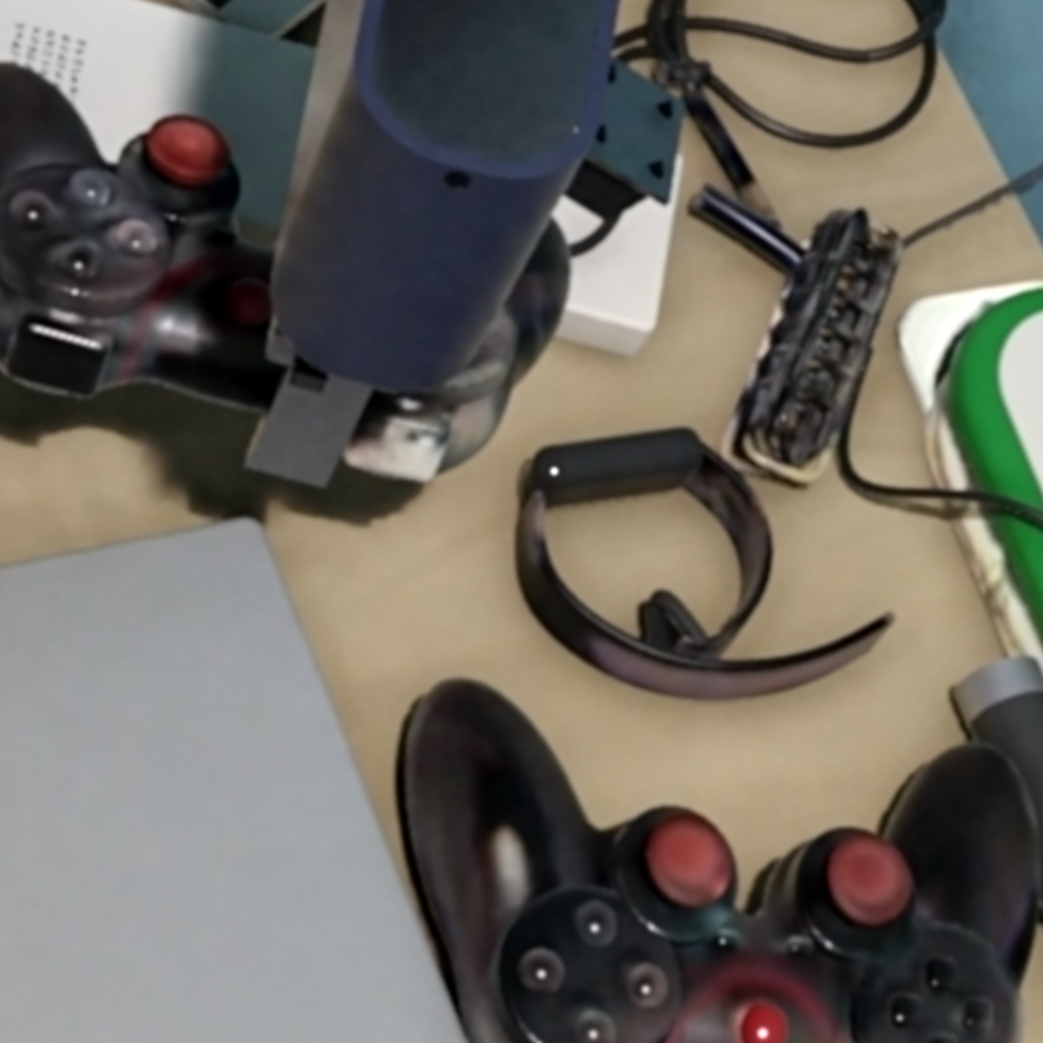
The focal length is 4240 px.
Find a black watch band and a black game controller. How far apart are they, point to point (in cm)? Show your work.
Black watch band: at (602, 639), depth ≈ 103.3 cm
Black game controller: at (112, 283), depth ≈ 94.2 cm
Offset across the image ≈ 14.0 cm
Depth offset = 103.3 - 94.2 = 9.1 cm
Total distance = sqrt(offset across the image^2 + depth offset^2) = sqrt(14.0^2 + 9.1^2) = 16.7 cm
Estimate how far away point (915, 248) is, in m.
1.134
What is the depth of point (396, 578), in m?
1.045
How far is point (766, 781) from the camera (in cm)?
104.2
